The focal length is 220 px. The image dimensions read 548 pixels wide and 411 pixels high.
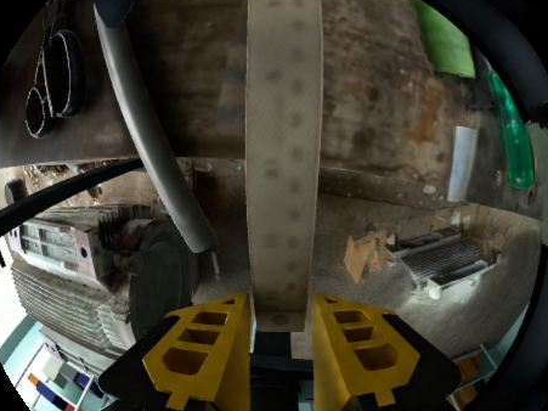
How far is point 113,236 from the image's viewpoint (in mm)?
596

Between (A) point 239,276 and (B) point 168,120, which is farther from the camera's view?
(A) point 239,276

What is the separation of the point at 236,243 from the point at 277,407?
112.4cm

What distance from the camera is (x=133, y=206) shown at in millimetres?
743

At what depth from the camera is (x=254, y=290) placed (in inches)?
3.38

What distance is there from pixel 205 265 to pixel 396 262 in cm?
123.1

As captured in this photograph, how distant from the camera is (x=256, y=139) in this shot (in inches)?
2.56

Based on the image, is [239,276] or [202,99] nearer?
[202,99]

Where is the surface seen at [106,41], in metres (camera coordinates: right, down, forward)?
(-0.097, -0.095, 0.076)

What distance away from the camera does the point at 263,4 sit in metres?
0.049

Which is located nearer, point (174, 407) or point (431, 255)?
point (174, 407)

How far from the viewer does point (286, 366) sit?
168mm

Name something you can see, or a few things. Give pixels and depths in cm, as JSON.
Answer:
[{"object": "brown carton", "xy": [362, 238], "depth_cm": 112.9}, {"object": "white strip", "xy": [463, 158], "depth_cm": 10.4}, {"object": "black scissors", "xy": [65, 100], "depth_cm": 9.8}]

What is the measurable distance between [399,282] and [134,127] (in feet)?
5.479

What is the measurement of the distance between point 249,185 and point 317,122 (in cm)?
2.9

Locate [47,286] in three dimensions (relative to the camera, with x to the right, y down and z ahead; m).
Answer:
(-0.750, 0.247, 0.416)

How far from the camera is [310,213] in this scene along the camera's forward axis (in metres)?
0.073

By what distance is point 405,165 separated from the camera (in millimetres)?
118
